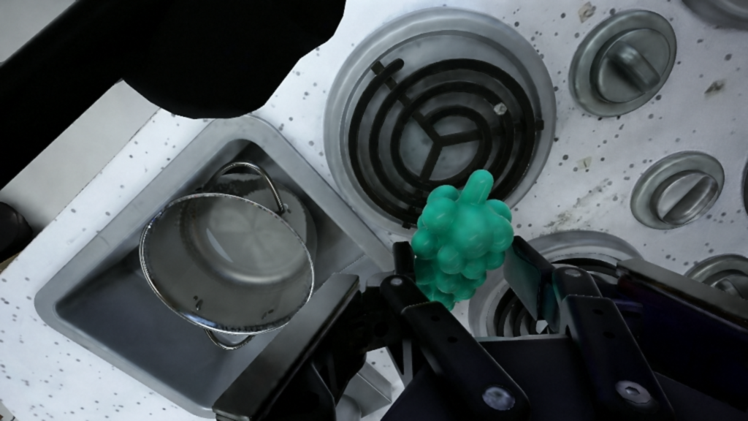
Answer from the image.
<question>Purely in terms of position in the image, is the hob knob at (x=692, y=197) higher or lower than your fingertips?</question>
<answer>higher</answer>
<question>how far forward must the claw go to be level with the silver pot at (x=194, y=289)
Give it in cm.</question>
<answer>about 11 cm</answer>
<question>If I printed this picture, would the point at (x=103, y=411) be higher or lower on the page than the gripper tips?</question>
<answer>lower</answer>
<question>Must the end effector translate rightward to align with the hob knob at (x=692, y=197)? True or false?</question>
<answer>true</answer>
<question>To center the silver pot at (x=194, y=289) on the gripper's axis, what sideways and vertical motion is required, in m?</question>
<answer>0.20 m to the left, 0.09 m down</answer>
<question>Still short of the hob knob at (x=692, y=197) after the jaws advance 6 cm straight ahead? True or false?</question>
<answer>false</answer>
